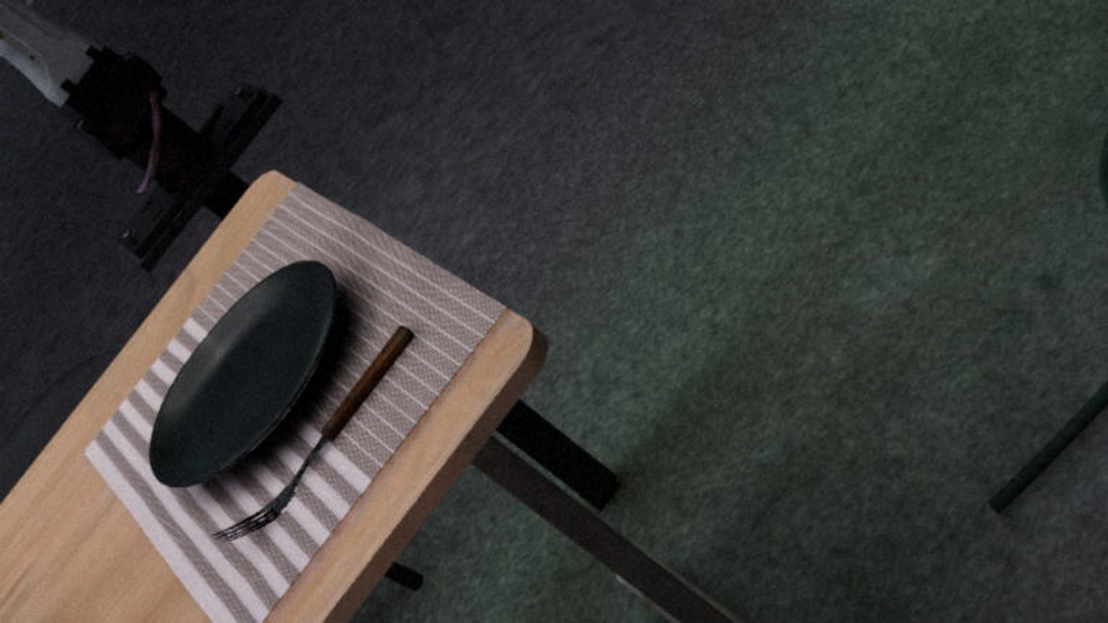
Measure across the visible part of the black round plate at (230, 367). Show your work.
True size ≈ 21.0 cm
Opposite edges: (161, 482), (330, 271)
Size in pixels = √((330 - 161)² + (482 - 271)²) = 270 px
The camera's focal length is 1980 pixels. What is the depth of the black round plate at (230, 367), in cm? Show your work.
Depth = focal length × true size / size in pixels = 1980 × 21.0 / 270 = 154.0 cm
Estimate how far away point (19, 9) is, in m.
1.80
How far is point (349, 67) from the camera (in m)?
3.51
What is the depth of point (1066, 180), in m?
1.99
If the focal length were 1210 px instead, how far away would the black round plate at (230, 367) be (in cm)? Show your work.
Depth = focal length × true size / size in pixels = 1210 × 21.0 / 270 = 94.1 cm
